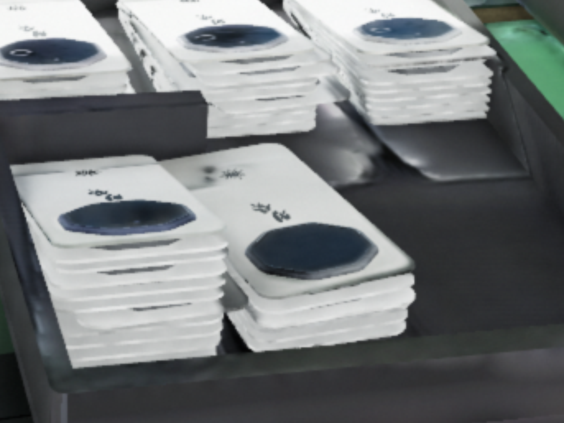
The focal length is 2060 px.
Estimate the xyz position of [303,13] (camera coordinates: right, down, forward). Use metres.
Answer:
(0.012, -0.114, 1.191)

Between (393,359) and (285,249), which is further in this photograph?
(285,249)

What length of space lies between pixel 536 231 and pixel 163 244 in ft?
0.73

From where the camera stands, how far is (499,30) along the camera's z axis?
127.5 centimetres

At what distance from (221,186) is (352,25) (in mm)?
180

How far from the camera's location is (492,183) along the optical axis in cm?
105.3

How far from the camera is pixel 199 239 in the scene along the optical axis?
881mm

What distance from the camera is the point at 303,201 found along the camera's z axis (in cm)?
98.6

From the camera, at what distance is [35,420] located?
0.85 metres

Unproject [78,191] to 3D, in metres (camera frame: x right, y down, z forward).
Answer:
(-0.094, -0.009, 0.953)

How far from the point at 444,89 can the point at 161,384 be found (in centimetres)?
35.5

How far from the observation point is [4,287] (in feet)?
3.03

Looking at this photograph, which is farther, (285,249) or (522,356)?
(285,249)

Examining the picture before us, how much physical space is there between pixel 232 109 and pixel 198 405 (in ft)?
0.93

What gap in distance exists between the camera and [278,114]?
1.08 m

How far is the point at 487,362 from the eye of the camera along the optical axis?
33.31 inches
